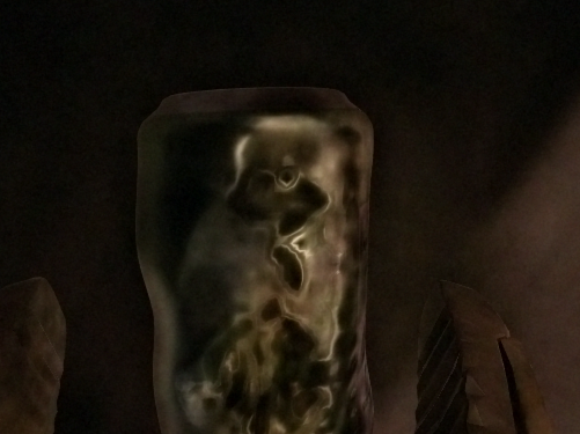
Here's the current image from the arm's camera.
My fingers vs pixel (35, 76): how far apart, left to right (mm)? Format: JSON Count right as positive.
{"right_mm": -94}
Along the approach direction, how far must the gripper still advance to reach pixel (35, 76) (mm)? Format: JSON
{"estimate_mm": 87}
